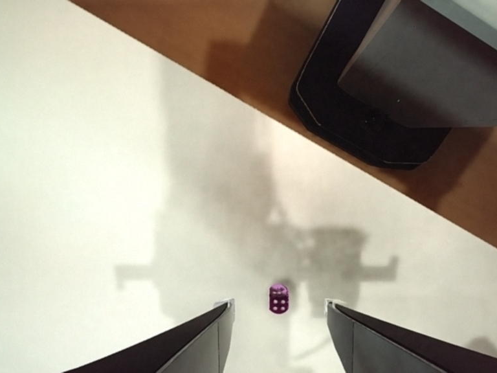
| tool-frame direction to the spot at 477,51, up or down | up |
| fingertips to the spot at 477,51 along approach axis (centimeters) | 21 |
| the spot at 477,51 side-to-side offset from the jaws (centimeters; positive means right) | 30 |
